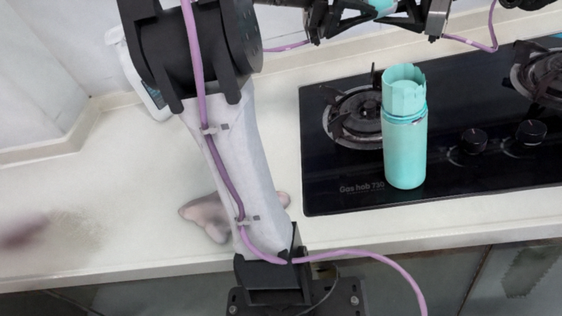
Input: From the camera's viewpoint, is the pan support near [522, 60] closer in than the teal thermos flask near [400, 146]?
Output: No.
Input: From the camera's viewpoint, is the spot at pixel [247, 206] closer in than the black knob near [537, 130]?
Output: Yes.
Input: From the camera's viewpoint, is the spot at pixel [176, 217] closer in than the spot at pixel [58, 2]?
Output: Yes.
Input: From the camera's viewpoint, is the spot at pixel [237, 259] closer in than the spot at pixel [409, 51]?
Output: Yes.
